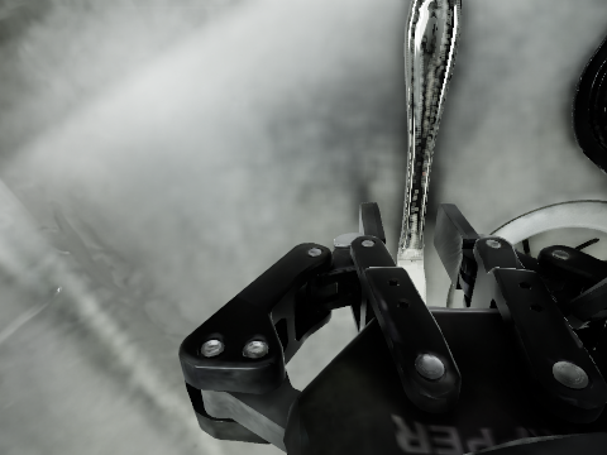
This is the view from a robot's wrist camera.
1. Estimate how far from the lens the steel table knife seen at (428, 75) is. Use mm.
140 millimetres
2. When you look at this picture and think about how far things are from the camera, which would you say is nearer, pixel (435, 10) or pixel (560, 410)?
pixel (560, 410)
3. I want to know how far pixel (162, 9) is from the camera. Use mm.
147 millimetres
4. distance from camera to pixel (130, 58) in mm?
156 millimetres
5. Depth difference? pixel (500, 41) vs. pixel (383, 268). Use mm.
40 millimetres
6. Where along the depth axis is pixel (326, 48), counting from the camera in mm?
148 millimetres
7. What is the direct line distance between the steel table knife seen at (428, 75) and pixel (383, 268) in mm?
86 millimetres
